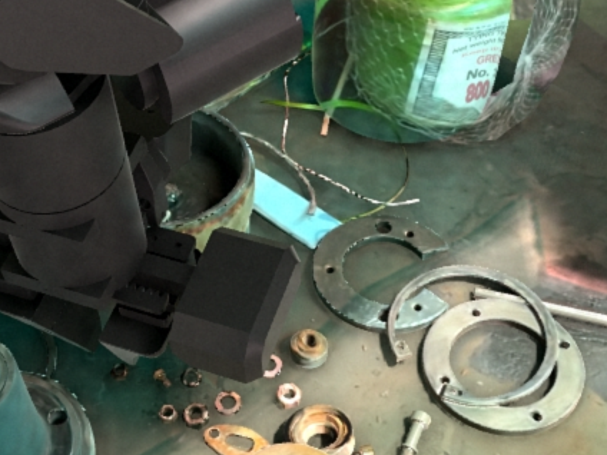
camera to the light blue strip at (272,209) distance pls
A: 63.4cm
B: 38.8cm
A
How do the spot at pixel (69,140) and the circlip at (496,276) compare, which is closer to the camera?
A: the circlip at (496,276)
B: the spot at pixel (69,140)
B
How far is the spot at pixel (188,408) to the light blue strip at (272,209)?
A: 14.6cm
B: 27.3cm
A
